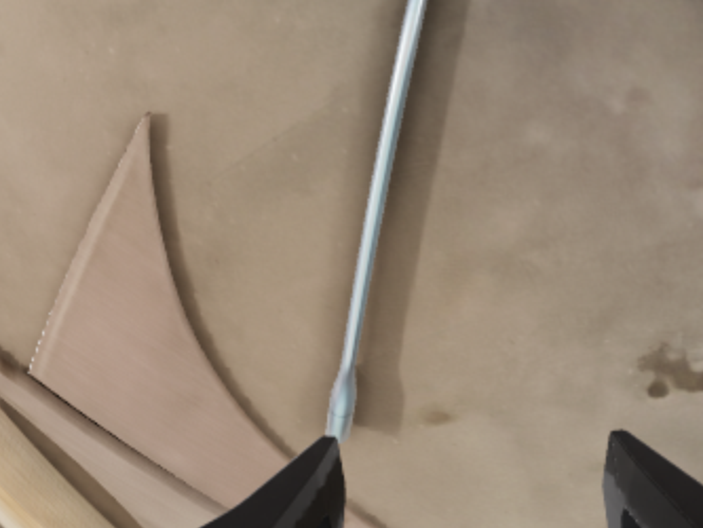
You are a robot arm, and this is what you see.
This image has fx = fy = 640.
Query: Judging from the image, how far is the spot at pixel (x=136, y=298) from the spot at pixel (x=632, y=410) in cm? Answer in JSON.
Result: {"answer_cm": 26.5}
Query: Could you estimate how far the brown curved wooden offcut seen at (x=165, y=408) is from the camera in cm? Answer in JSON.
Result: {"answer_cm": 36.8}
Query: What's the camera depth reading for the spot at pixel (x=376, y=62) in cm? Answer in JSON.
Result: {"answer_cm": 24.3}
Query: What distance is the spot at pixel (x=459, y=480) from the camera at in cm? Answer in JSON.
Result: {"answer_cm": 35.3}
Query: If I'm looking through this camera, how far away is the spot at pixel (x=516, y=362) in cm? Answer in JSON.
Result: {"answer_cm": 30.0}
Query: How long would a straight line from the brown curved wooden offcut seen at (x=165, y=408) to the spot at pixel (x=516, y=362) be in cm? Answer in JSON.
Result: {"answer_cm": 20.7}
